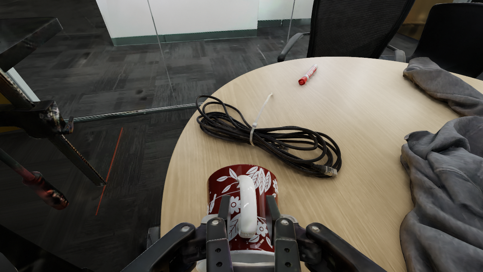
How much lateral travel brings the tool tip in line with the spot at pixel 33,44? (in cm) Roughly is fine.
27 centimeters left
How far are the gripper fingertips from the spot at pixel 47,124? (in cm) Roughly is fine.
about 24 centimeters
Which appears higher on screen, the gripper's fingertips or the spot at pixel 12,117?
the spot at pixel 12,117
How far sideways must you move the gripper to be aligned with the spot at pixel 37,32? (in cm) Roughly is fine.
28 centimeters left
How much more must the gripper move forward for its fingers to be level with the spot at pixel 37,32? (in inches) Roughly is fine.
about 5 inches
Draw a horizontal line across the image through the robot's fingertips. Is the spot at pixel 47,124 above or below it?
above
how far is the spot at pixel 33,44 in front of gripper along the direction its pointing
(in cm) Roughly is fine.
about 11 centimeters
